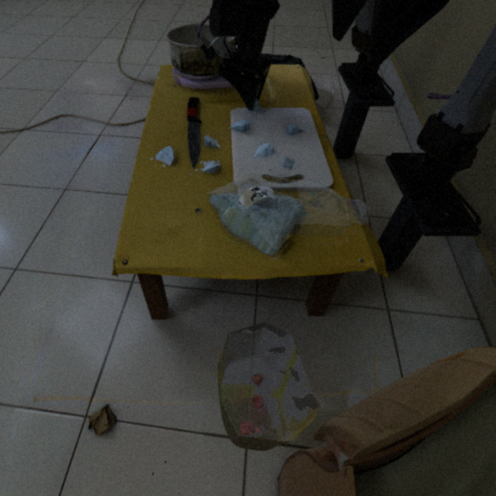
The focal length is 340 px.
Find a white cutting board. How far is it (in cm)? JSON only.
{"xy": [248, 143], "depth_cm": 78.7}
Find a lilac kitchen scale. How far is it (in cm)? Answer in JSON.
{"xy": [210, 81], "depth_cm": 95.3}
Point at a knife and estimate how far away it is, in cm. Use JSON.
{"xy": [193, 128], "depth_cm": 83.1}
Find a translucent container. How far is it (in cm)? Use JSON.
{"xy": [259, 357], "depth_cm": 70.7}
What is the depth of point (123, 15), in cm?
208.1
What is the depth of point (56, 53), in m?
1.717
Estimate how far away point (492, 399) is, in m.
0.359
